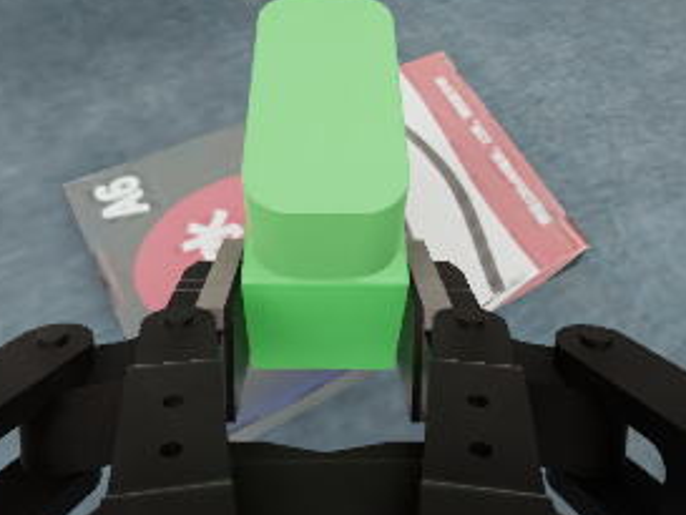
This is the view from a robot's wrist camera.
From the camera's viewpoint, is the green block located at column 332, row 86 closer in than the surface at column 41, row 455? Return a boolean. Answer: False
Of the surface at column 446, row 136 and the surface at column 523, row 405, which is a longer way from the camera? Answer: surface at column 446, row 136
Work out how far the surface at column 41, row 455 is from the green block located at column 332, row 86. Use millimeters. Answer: 78
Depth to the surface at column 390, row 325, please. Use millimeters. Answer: 144
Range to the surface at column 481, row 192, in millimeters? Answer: 250
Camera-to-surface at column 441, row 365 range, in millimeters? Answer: 96
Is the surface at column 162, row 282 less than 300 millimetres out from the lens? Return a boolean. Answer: True
